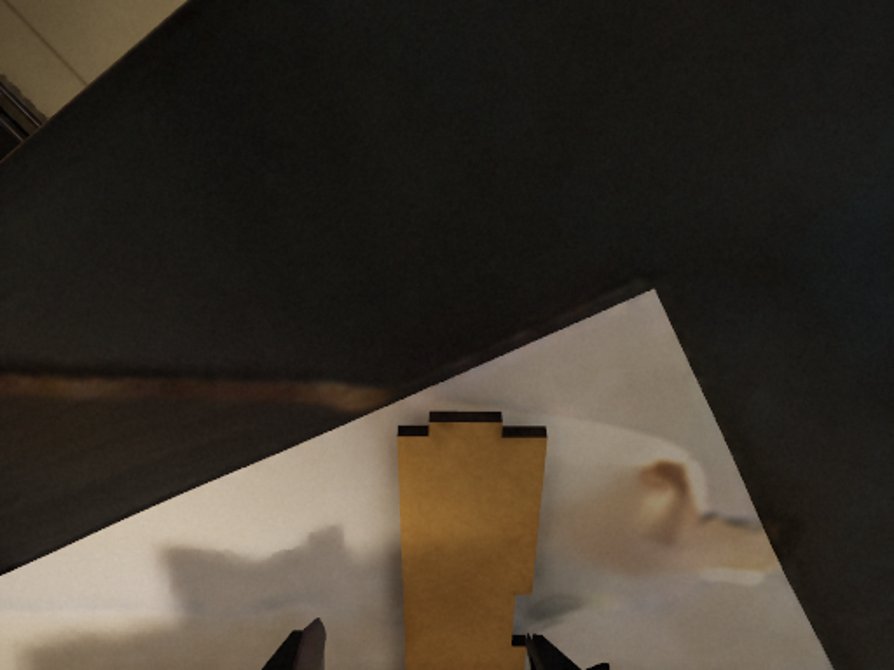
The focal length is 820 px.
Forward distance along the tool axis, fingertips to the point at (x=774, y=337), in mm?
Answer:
approx. 23 millimetres
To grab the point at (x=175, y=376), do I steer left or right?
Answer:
left
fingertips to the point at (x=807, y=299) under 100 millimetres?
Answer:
yes
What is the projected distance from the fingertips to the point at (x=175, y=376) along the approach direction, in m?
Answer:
approx. 0.023 metres
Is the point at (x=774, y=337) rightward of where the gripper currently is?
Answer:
yes
